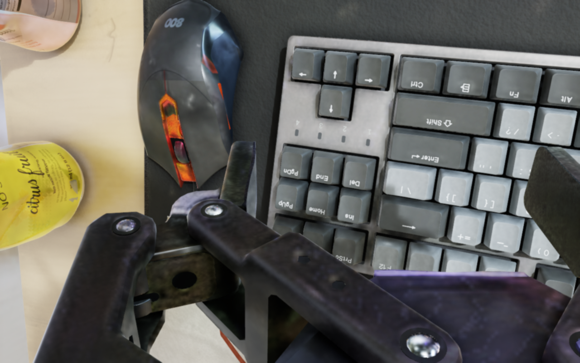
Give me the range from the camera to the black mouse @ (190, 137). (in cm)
32.5 cm
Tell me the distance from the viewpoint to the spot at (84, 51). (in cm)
38.2 cm
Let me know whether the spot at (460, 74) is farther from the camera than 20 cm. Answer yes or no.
Yes
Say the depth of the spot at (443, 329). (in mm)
89 mm
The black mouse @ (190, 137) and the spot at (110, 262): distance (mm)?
231 mm
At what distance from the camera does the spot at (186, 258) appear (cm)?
11.3 cm
